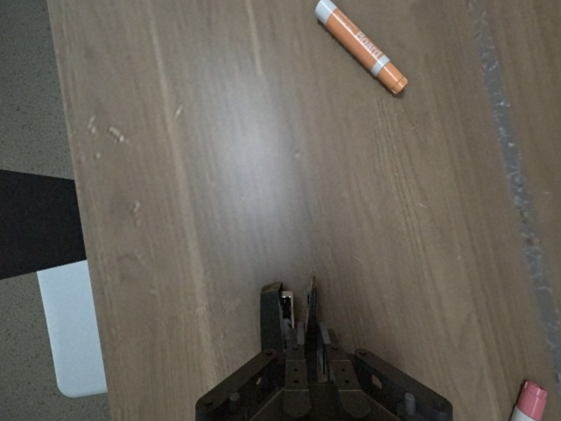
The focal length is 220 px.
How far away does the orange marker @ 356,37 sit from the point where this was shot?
0.213 m
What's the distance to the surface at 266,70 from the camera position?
0.239 m
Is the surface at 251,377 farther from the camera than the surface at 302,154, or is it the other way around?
the surface at 302,154
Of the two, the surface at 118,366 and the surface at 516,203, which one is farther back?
the surface at 118,366
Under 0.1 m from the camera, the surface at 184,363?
no
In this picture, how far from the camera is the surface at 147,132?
0.249 m
